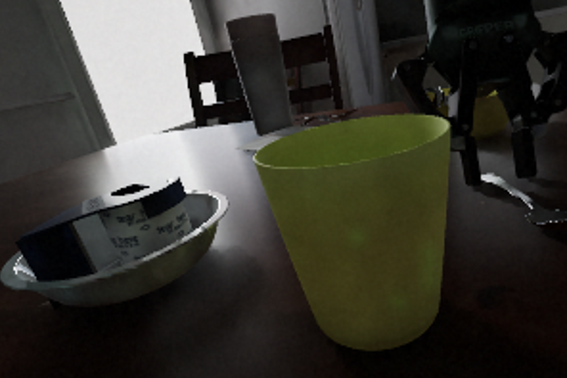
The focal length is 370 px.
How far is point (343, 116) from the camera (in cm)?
70.5
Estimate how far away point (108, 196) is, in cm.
23.7
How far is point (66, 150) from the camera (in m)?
1.413
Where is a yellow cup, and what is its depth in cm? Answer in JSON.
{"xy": [362, 194], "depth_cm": 11.3}
